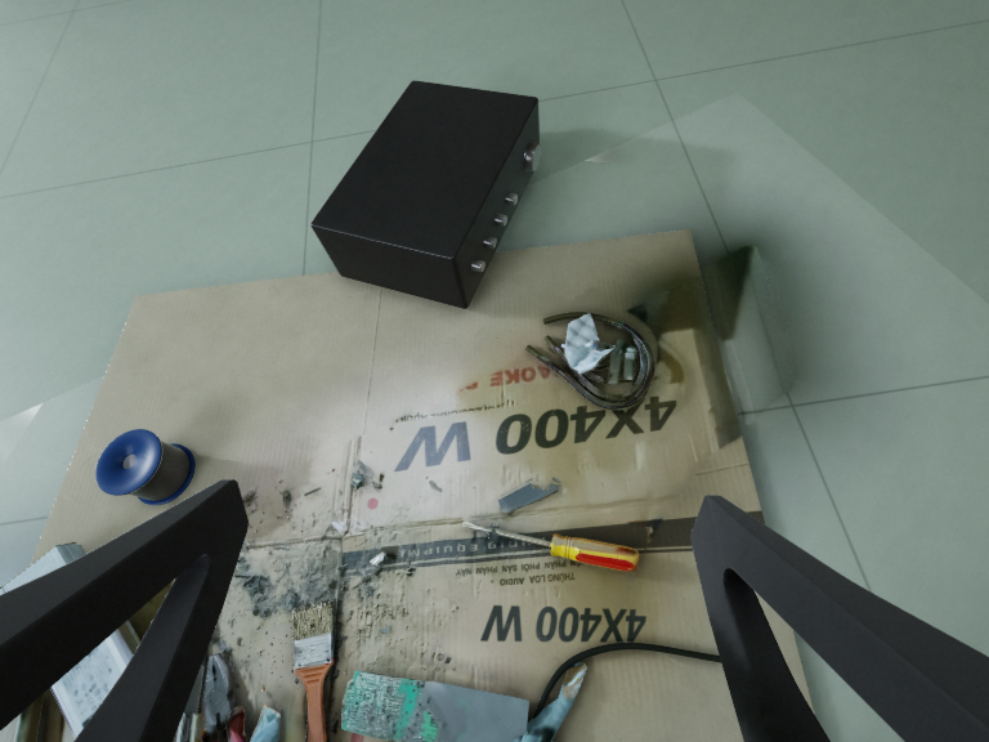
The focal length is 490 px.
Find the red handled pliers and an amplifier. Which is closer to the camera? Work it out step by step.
Red handled pliers: pixel (218, 716), depth ≈ 48.3 cm
Amplifier: pixel (425, 197), depth ≈ 61.2 cm
Depths: 48.3 < 61.2
Closer: red handled pliers
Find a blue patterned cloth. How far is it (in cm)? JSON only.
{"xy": [568, 692], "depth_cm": 45.7}
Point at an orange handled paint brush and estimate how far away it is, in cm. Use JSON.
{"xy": [309, 639], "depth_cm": 50.3}
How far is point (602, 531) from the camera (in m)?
0.526
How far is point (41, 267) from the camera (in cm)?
80.0
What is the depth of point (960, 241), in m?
0.641
